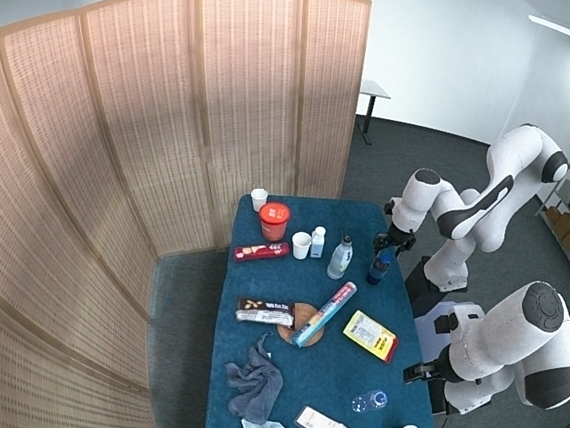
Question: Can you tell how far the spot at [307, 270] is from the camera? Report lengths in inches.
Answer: 38.0

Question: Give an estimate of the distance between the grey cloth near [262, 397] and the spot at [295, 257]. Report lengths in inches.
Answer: 21.0

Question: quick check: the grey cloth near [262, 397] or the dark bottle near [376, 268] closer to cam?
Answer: grey cloth

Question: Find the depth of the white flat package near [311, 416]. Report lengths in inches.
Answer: 22.9

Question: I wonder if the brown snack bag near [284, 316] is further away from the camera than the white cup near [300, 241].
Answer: no

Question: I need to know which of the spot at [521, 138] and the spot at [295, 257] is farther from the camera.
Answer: spot at [295, 257]

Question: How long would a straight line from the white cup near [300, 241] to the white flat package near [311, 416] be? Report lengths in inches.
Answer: 24.9

